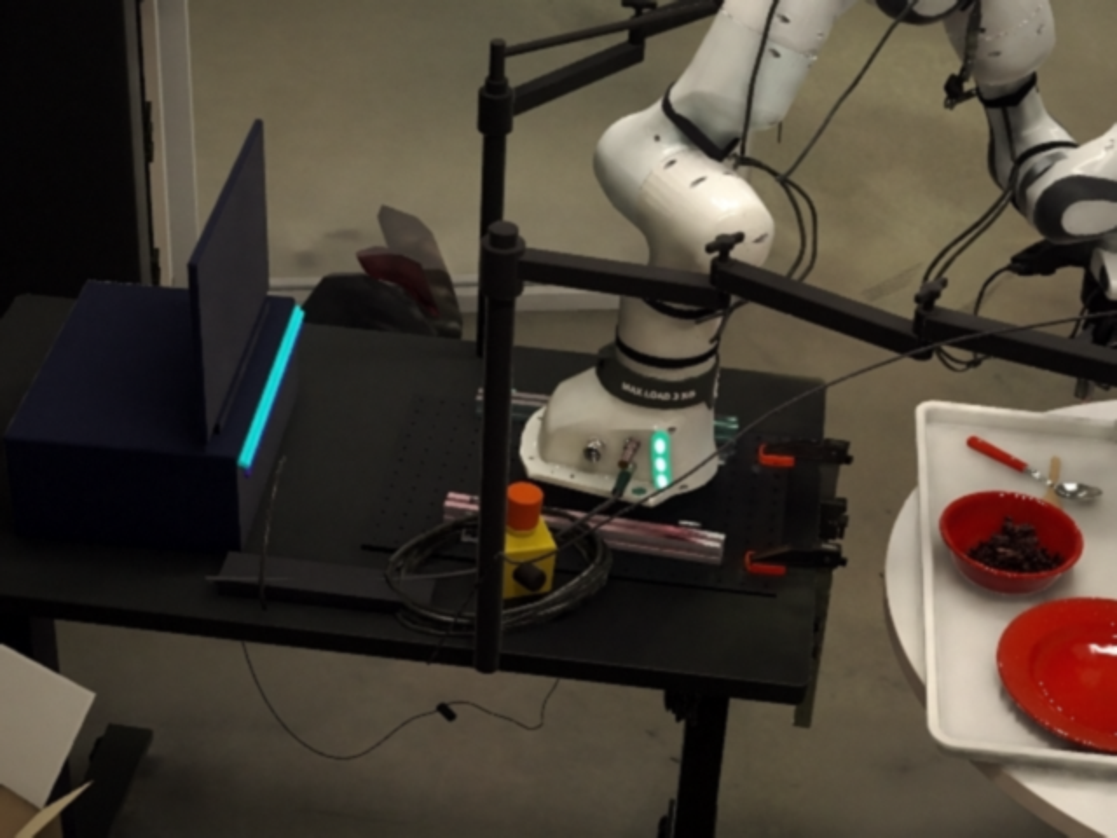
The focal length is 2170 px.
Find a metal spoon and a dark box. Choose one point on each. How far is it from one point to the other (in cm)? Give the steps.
Metal spoon: pixel (983, 446), depth ≈ 270.7 cm
Dark box: pixel (138, 437), depth ≈ 230.0 cm
Gap across the image ≈ 97.4 cm
Depth gap = 270.7 - 230.0 = 40.7 cm
Total distance = √(gap across the image² + depth gap²) = √(97.4² + 40.7²) = 105.6 cm
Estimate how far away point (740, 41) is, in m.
2.168
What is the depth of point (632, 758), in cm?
328.7
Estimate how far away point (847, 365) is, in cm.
423.7
